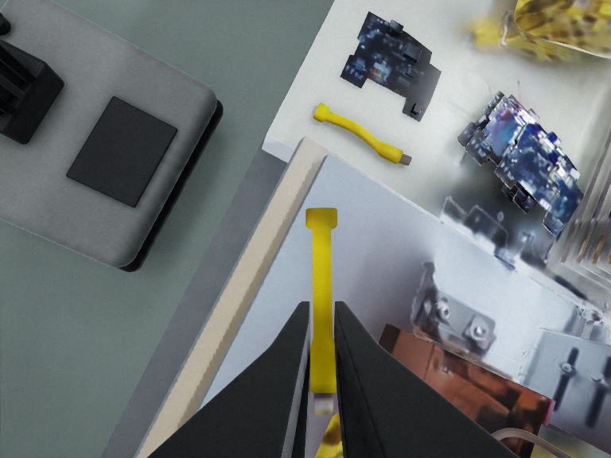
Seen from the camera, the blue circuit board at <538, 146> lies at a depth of 22.4 cm.
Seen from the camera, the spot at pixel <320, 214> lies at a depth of 11.9 cm.
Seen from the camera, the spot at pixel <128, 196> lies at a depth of 75.5 cm.
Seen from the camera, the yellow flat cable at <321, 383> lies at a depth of 11.3 cm.
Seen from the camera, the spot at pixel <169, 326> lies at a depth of 21.9 cm.
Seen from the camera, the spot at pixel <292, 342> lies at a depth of 8.1 cm.
